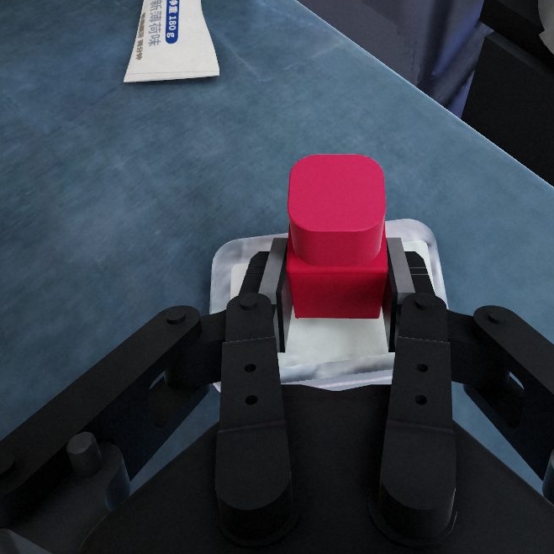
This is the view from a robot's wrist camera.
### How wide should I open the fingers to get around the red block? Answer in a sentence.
It measures about 0.031 meters.

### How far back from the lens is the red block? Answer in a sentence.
I'd say 0.152 meters.

